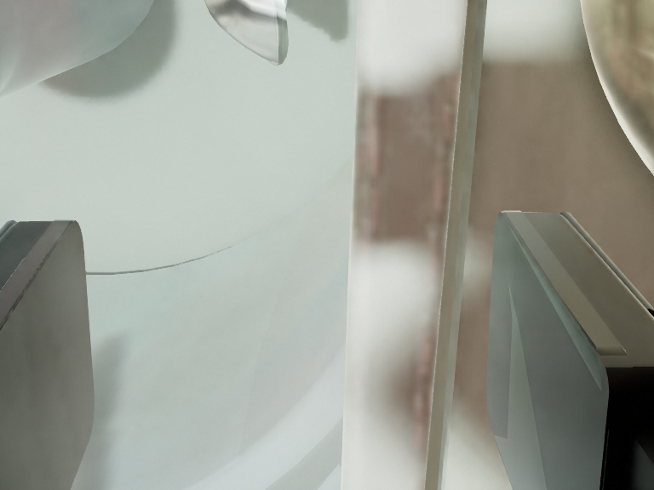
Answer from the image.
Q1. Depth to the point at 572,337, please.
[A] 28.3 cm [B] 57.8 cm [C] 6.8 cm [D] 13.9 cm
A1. [C] 6.8 cm

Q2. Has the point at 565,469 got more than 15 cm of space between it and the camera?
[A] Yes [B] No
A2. [B] No

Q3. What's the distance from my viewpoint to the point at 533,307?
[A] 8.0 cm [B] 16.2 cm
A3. [A] 8.0 cm

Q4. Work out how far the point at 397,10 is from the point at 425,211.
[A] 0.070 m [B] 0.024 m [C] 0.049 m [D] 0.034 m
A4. [D] 0.034 m

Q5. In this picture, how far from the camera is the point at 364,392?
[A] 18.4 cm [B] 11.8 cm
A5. [A] 18.4 cm

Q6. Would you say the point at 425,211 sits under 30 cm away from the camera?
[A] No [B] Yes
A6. [B] Yes

